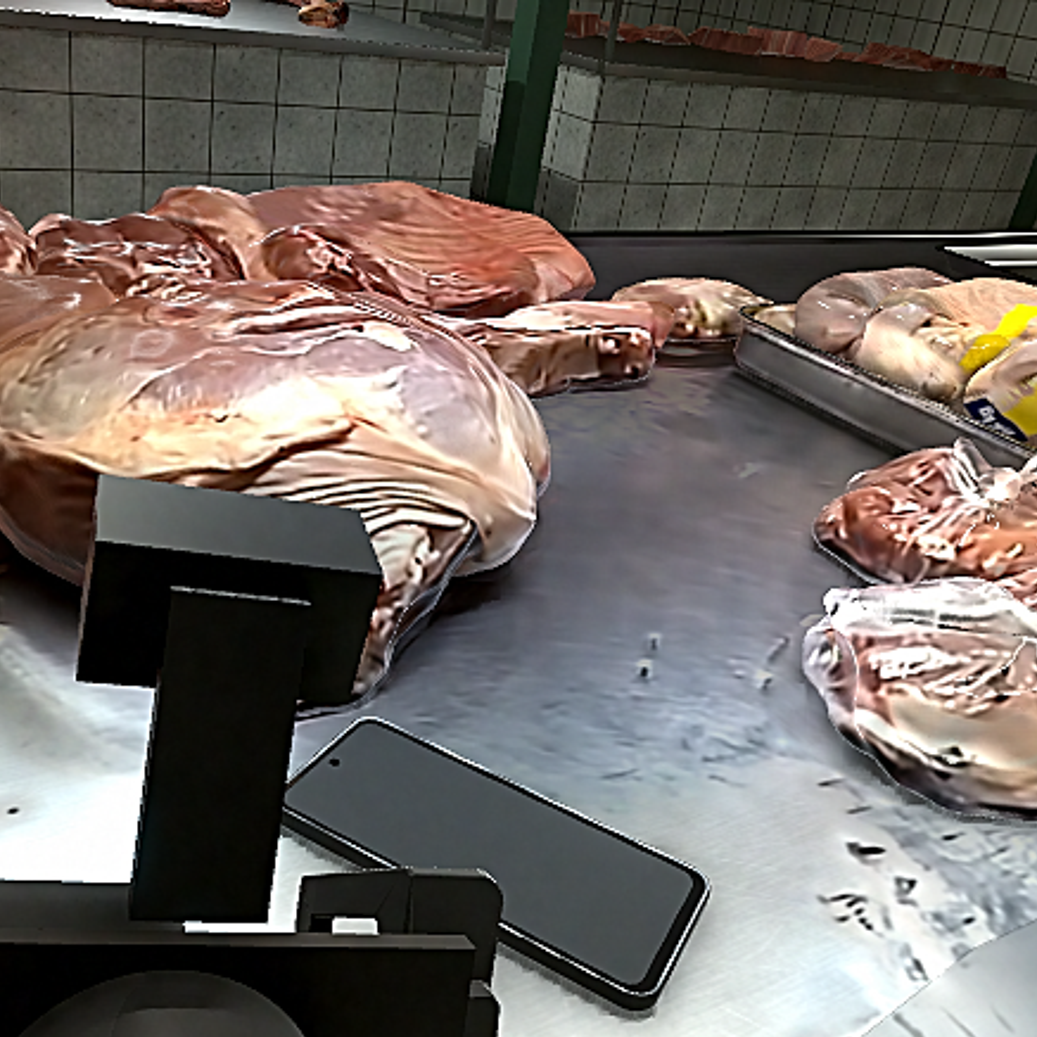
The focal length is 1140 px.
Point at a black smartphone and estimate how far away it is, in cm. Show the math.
Location: (589, 895)
Opposite edges: (306, 761), (683, 950)
Apparent span = √((683 − 306)² + (950 − 761)²) = 422 px
Actual span ≈ 16.8 cm
Distance = focal length × actual span / apparent span = 1140 × 16.8 / 422 = 45.4 cm
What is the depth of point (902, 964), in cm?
44.0
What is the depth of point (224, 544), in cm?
16.7
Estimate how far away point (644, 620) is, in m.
0.642
